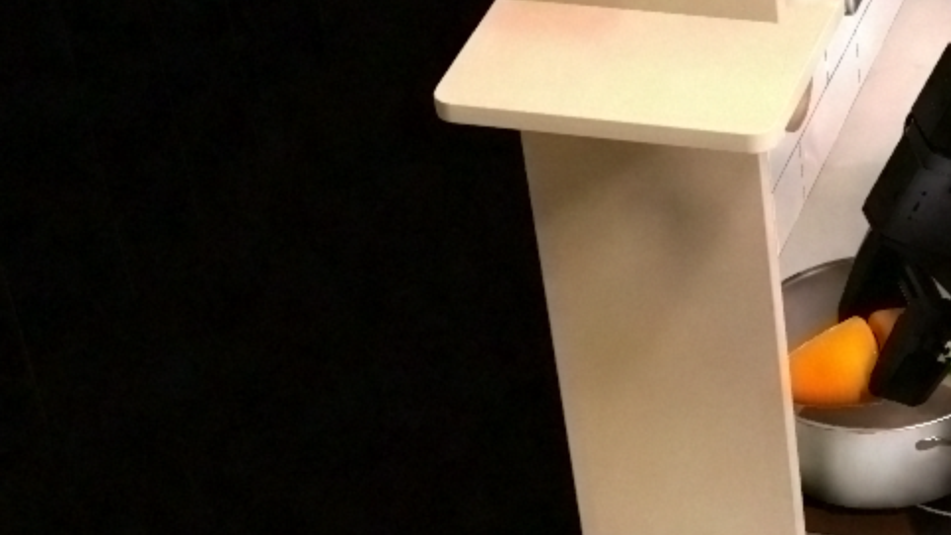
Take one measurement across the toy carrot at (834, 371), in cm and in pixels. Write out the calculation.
True size ≈ 3.3 cm
Opposite edges: (830, 328), (838, 406)
Size in the image = √((838 − 830)² + (406 − 328)²) = 78 px
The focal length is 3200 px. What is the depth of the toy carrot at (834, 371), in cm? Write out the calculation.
Depth = focal length × true size ÷ size in the image = 3200 × 3.3 ÷ 78 = 135.4 cm
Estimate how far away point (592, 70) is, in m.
1.127
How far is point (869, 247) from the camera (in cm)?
133.4
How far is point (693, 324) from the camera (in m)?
1.240
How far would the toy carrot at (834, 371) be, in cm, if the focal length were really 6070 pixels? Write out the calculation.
Depth = focal length × true size ÷ size in the image = 6070 × 3.3 ÷ 78 = 256.8 cm
